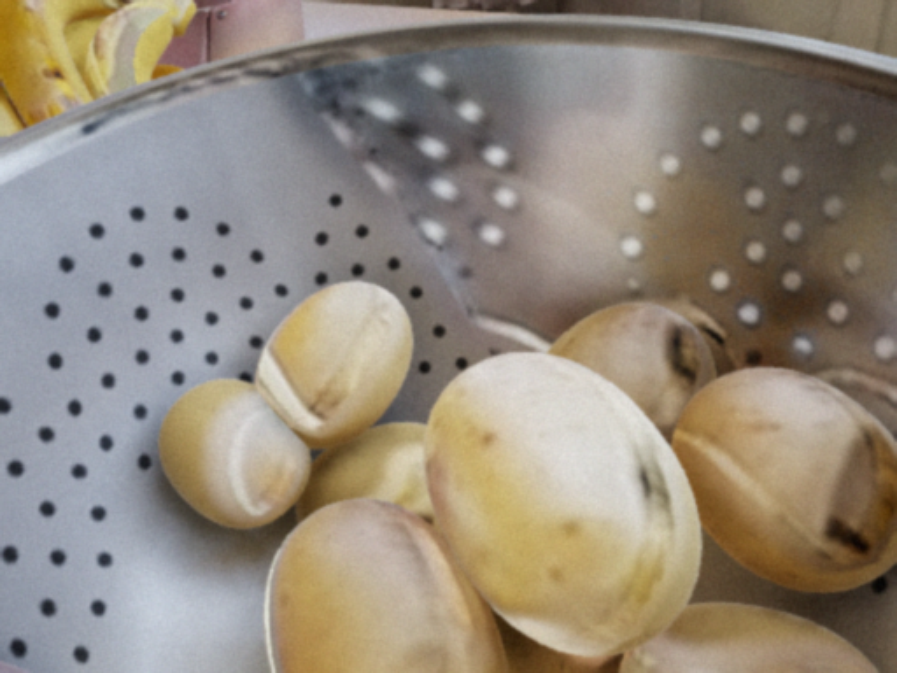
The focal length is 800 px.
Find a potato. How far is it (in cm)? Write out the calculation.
Pixel: (556, 475)
Opposite edges: (463, 371), (660, 633)
Size in pixels = sqrt((660 - 463)**2 + (633 - 371)**2) = 328 px
Physical size ~ 5.5 cm
Depth = focal length * physical size / size in pixels = 800 * 5.5 / 328 = 13.4 cm
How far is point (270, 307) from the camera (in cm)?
20.8
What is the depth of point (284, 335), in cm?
18.3
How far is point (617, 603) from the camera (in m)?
0.12
